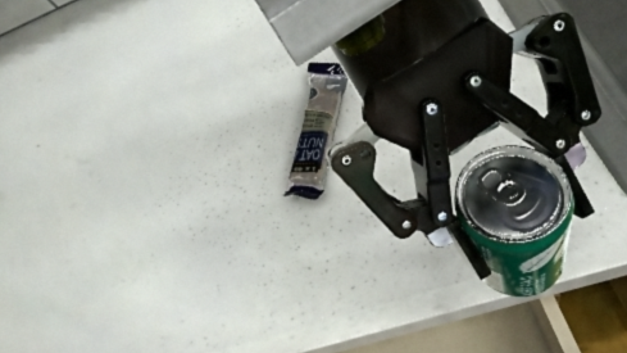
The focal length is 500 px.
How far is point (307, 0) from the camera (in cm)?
15.3
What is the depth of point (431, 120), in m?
0.25
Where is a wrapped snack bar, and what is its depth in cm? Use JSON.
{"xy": [319, 122], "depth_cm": 50.8}
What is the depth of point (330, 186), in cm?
49.1
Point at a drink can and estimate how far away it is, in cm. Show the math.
Pixel: (523, 203)
Endpoints: (470, 238), (572, 197)
Span in pixels = √((572 − 470)² + (238 − 197)²) = 110 px
True span ≈ 5.2 cm
Distance = focal length × true span / span in pixels = 500 × 5.2 / 110 = 23.6 cm
